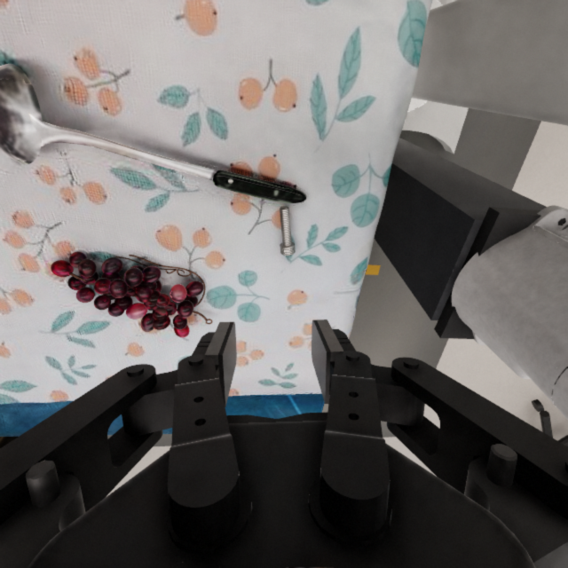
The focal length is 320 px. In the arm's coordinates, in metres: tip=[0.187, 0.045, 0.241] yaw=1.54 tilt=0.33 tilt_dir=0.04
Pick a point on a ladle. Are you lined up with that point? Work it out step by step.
Ladle: at (19, 119)
Going straight down, the gripper lands at: (265, 201)
Offset right in the picture ~ -0.175 m
Offset up in the picture ~ 0.078 m
Picture right, in the arm's axes = (cos(yaw), sin(yaw)) = (cos(1.54), sin(1.54)) = (0.031, 1.000)
Picture up, in the arm's axes = (-sin(yaw), cos(yaw)) = (-1.000, 0.031)
Move = offset right * picture right + offset up * picture up = -0.175 * (0.031, 1.000) + 0.078 * (-1.000, 0.031) = (-0.083, -0.173) m
Target = tip + move = (0.187, 0.045) + (-0.083, -0.173) = (0.104, -0.128) m
Distance to move = sqrt((-0.083)**2 + (-0.173)**2) = 0.192 m
Lined up (within 0.02 m)? 0.192 >= 0.02, so no
